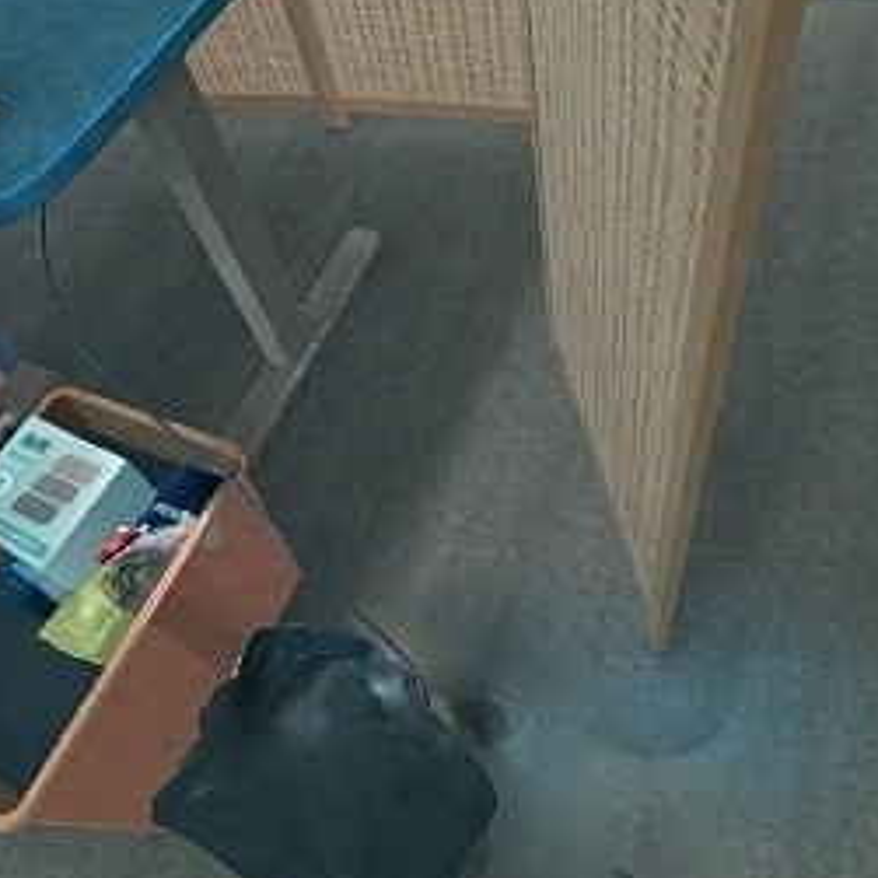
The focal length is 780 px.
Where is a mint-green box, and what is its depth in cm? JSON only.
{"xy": [50, 487], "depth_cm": 90.0}
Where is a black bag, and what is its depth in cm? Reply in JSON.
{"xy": [281, 785], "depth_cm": 73.3}
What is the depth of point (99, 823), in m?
0.84
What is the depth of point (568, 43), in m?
0.66
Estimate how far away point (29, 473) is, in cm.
92.0
